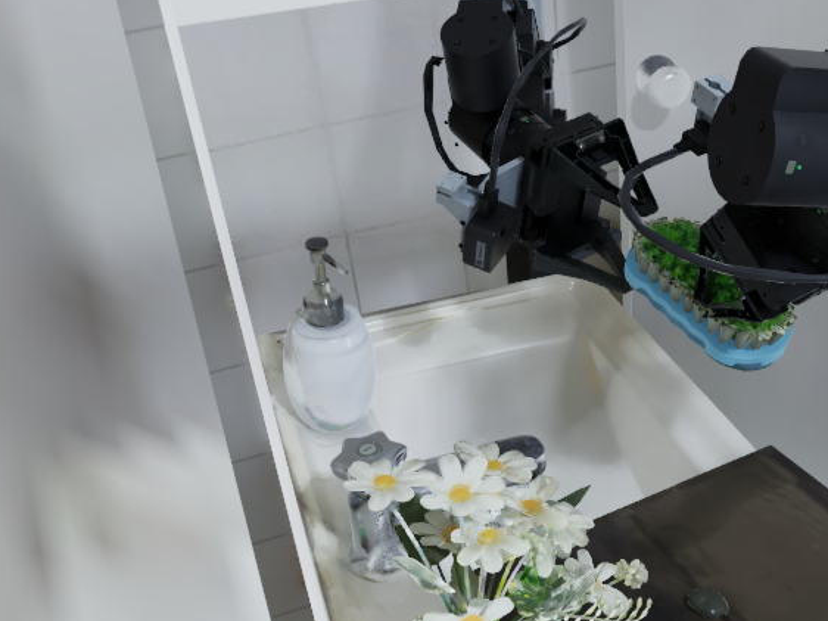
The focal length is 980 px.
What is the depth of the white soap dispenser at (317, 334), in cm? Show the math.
Physical size ≈ 6.5 cm
Endpoints: (285, 334), (369, 334)
Apparent size = 369 - 285 = 84 px
Depth = focal length · physical size / apparent size = 980 · 6.5 / 84 = 75.8 cm
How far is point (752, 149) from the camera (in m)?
0.455
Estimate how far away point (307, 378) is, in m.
0.759
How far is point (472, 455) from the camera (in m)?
0.516
